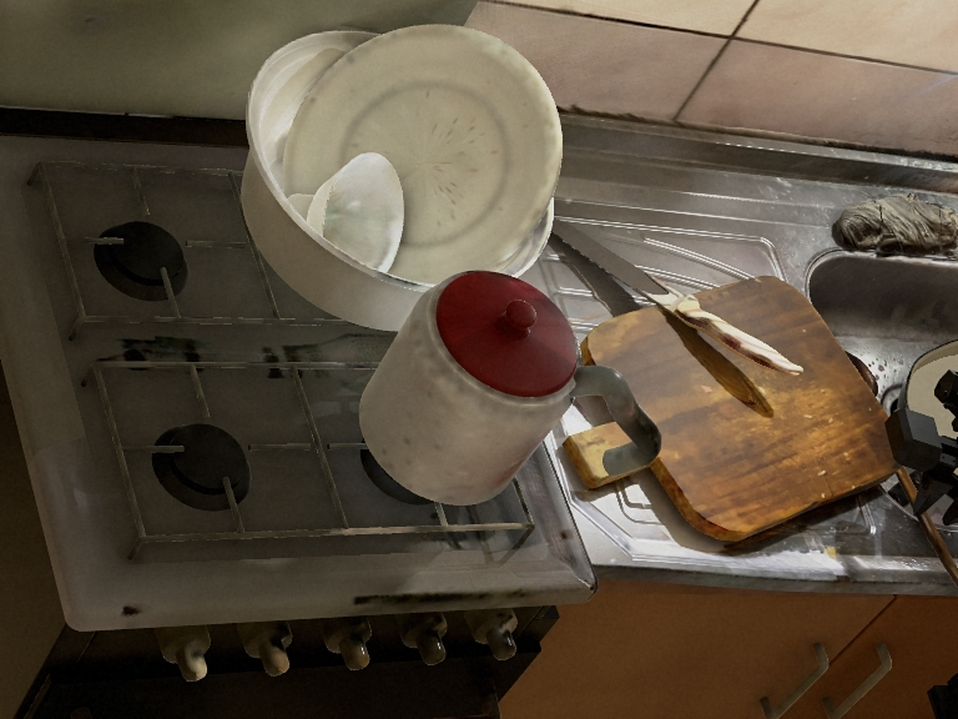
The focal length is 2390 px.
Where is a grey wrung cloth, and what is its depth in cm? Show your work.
Location: (927, 222)
Endpoints: (896, 250), (898, 194)
Apparent span = √((898 − 896)² + (250 − 194)²) = 56 px
Physical span ≈ 6.1 cm
Depth = focal length × physical span / apparent span = 2390 × 6.1 / 56 = 260.3 cm
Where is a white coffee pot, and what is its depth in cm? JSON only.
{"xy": [464, 451], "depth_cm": 197.5}
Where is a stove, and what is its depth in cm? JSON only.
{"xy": [136, 544], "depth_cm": 189.2}
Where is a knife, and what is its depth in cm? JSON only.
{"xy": [649, 290], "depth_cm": 235.4}
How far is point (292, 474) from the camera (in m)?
2.03
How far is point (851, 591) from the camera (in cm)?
228.4
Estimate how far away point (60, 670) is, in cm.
193.1
